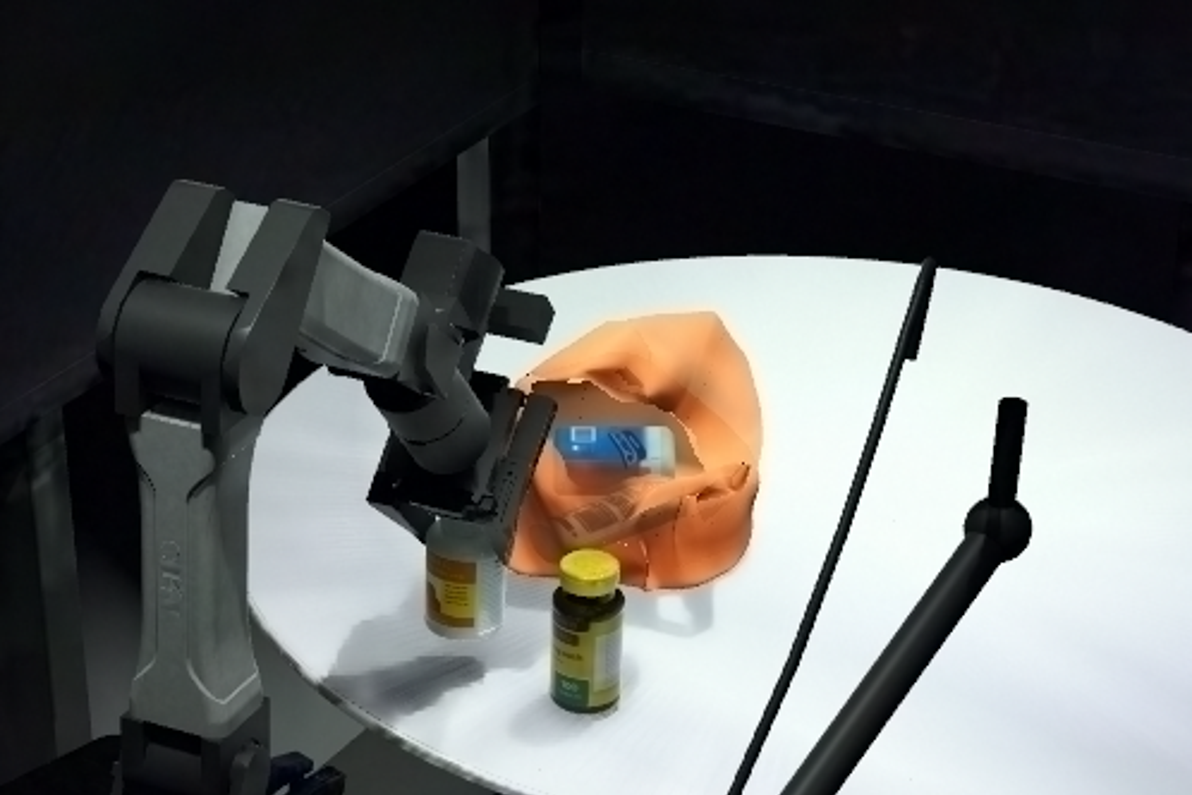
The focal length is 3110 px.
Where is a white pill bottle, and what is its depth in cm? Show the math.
Location: (470, 566)
Edges: (426, 580), (504, 580)
Size in the image = 504 - 426 = 78 px
Real size ≈ 5.3 cm
Depth = focal length × real size / size in the image = 3110 × 5.3 / 78 = 211.3 cm
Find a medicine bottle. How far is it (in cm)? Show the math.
Location: (587, 621)
Edges: (550, 650), (622, 652)
Size in the image = √((622 - 550)² + (652 - 650)²) = 72 px
Real size ≈ 4.8 cm
Depth = focal length × real size / size in the image = 3110 × 4.8 / 72 = 207.3 cm
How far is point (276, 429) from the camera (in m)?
2.500
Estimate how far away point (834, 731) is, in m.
1.493
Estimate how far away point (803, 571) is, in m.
2.295
